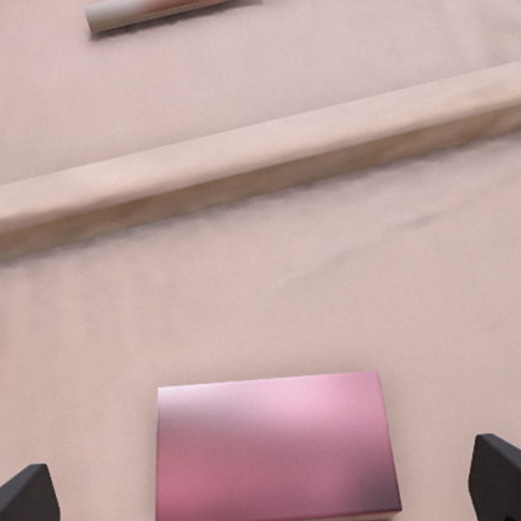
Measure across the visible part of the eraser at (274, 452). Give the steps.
Real size ≈ 5.8 cm
Endpoints: (155, 462), (390, 443)
Size in the image = √((390 − 155)² + (462 − 443)²) = 236 px
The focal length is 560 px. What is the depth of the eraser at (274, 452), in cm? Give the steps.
Distance = focal length × real size ÷ size in the image = 560 × 5.8 ÷ 236 = 13.8 cm
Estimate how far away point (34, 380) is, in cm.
16.2
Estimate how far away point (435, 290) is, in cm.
17.3
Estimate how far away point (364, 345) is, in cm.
16.5
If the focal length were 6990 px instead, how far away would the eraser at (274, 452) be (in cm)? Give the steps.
Distance = focal length × real size ÷ size in the image = 6990 × 5.8 ÷ 236 = 171.8 cm
